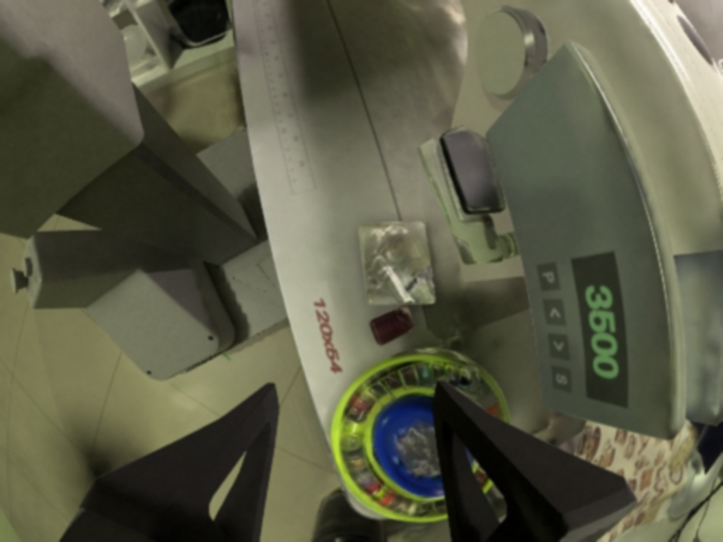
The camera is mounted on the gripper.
**Question:** Pick the farther one: the sewing machine dial near (499, 43) or the cream printed fabric near (674, 450). Return JSON.
**Answer:** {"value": "cream printed fabric"}

**Question:** Out of the small clear case near (404, 256) and the black rectangular block near (465, 205), which is closer in? Return JSON.
**Answer:** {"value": "black rectangular block"}

**Question:** Is the neon green bobbin ring near (352, 458) set back farther from the camera than the spot at (566, 330)? Return JSON.
**Answer:** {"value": true}

